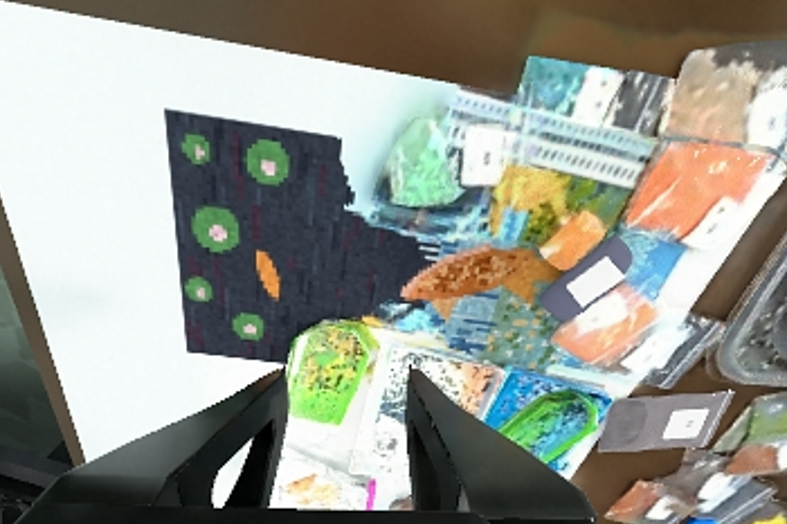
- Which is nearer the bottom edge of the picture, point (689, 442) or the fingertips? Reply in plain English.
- Point (689, 442) is closer to the bottom edge than the fingertips.
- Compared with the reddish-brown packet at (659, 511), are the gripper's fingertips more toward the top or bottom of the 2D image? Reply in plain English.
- The gripper's fingertips are closer to the top edge than the reddish-brown packet at (659, 511).
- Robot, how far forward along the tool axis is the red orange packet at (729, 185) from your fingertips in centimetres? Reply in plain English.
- Roughly 10.1 cm ahead of the tips.
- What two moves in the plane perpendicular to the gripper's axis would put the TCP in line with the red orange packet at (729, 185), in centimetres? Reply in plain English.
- The in-plane displacement from the gripper axis to the red orange packet at (729, 185) amounts to 19.4 cm to the right and 5.0 cm up.
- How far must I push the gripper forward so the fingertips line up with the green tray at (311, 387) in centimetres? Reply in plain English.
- The green tray at (311, 387): 11.1 cm.
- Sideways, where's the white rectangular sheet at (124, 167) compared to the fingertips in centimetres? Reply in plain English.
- 12.2 cm to the left.
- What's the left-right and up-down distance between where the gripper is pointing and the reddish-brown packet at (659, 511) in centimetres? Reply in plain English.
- 25.2 cm to the right and 21.5 cm down should do it.
